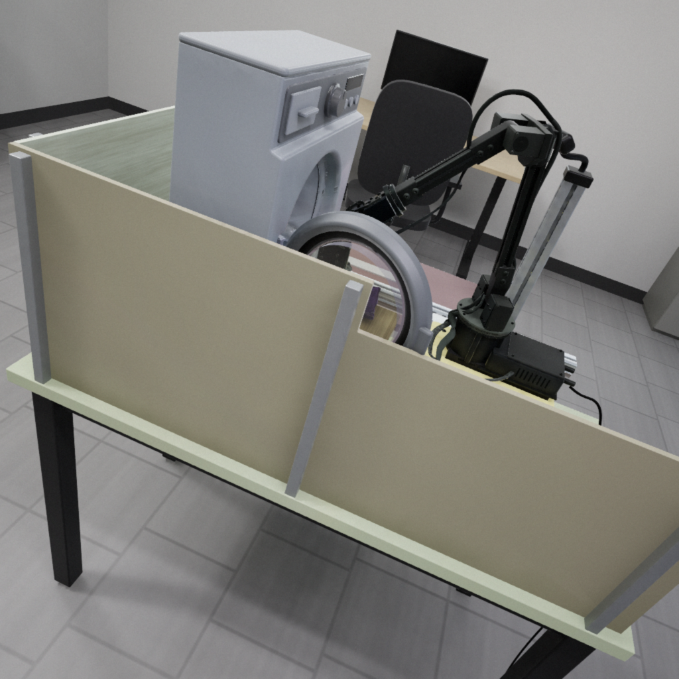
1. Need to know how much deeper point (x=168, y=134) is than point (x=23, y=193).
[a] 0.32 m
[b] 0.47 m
[a] 0.32 m
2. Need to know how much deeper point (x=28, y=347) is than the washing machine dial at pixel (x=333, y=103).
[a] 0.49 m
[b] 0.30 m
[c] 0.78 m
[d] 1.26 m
[d] 1.26 m
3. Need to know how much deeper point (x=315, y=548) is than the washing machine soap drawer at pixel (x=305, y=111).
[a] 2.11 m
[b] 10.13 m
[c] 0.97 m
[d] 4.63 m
[c] 0.97 m
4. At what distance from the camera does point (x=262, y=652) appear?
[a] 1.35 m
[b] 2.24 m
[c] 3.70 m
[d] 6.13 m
[a] 1.35 m
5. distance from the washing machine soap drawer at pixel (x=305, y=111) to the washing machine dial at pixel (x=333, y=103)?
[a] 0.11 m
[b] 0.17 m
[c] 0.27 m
[a] 0.11 m
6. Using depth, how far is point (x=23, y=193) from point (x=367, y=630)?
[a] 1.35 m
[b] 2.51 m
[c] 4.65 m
[a] 1.35 m
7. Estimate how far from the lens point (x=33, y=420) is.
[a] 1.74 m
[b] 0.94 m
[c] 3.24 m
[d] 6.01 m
[a] 1.74 m
